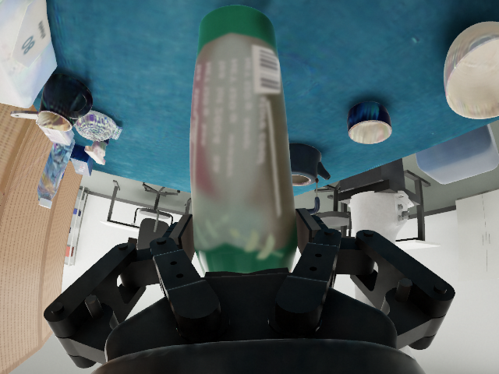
fingertips to the small cup at column 369, row 118 under 0.3 m?
=> yes
fingertips to the black teapot at column 305, row 156 under 0.5 m?
=> yes
